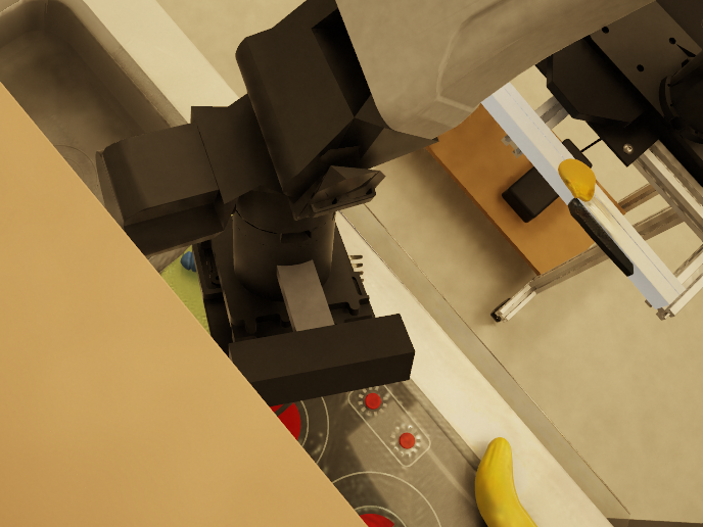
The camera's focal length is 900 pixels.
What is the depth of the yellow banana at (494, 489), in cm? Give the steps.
Actual span: about 2.9 cm
Endpoints: (475, 496), (513, 483)
Apparent span = sqrt((513 - 475)^2 + (496 - 483)^2) = 40 px
Distance = focal length * actual span / apparent span = 900 * 2.9 / 40 = 65.2 cm
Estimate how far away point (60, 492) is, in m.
0.201
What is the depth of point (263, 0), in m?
1.501
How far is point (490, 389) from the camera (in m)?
0.677
